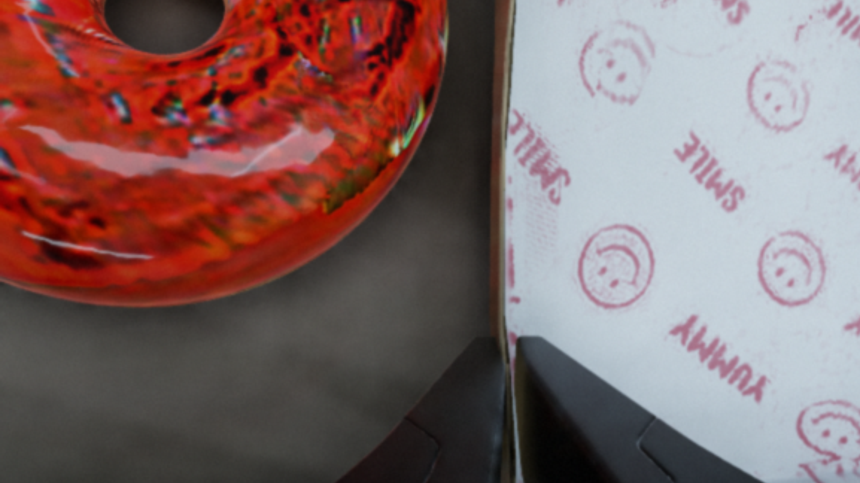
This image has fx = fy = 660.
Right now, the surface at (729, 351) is 6.2 cm from the gripper tips.
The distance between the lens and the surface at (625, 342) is 13.7 cm.
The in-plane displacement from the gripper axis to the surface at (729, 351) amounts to 5.2 cm right and 1.5 cm down.
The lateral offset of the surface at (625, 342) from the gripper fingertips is 2.7 cm right.
